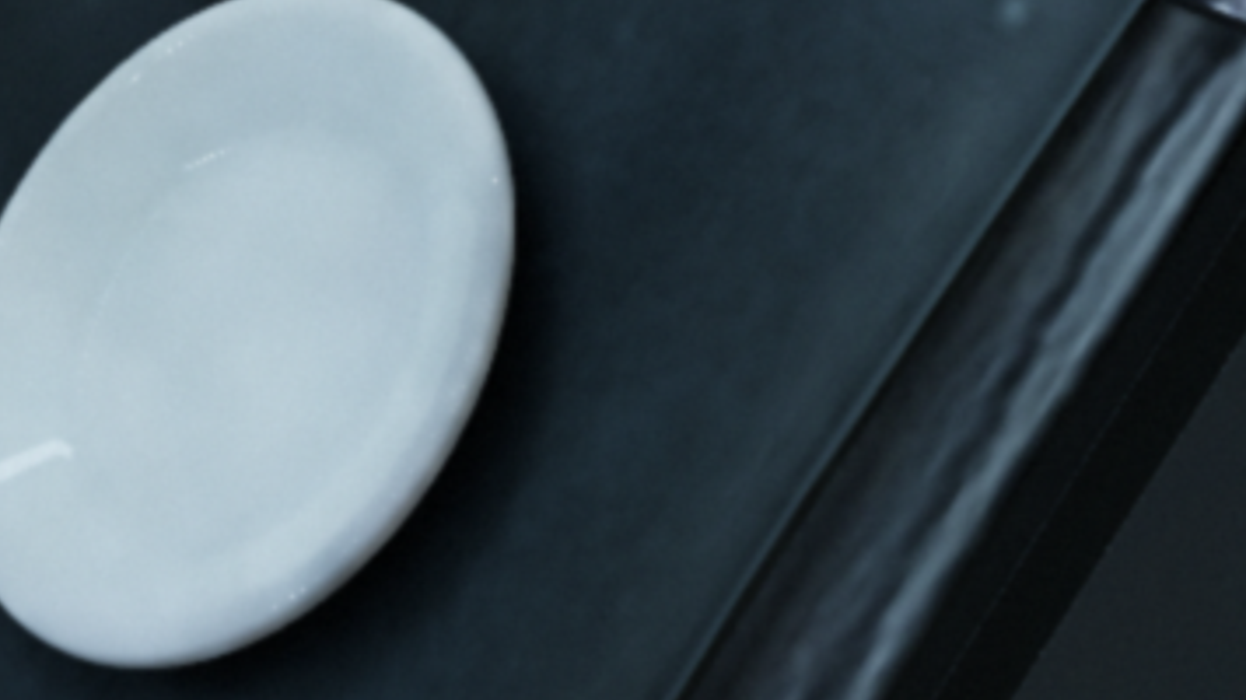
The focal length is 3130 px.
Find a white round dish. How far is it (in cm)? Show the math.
Position in the image: (201, 323)
Edge pixels: (66, 653), (393, 0)
Size in the image = sqrt((393 - 66)**2 + (653 - 0)**2) = 730 px
Actual size ~ 9.9 cm
Distance = focal length * actual size / size in the image = 3130 * 9.9 / 730 = 42.4 cm
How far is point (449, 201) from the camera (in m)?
0.42
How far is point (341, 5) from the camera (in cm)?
43.6
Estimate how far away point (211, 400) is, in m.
0.43
